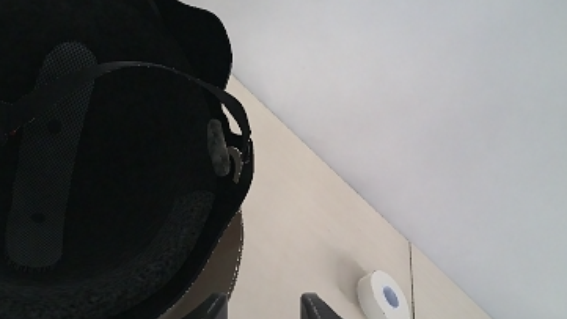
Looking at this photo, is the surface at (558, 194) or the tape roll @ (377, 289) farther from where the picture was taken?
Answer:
the surface at (558, 194)
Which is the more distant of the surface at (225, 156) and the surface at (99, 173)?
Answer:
the surface at (99, 173)
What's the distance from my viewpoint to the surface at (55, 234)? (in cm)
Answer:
26.6 centimeters
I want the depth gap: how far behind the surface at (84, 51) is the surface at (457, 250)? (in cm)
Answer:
38.1 centimeters
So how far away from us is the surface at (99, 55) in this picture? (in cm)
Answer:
31.8 centimeters
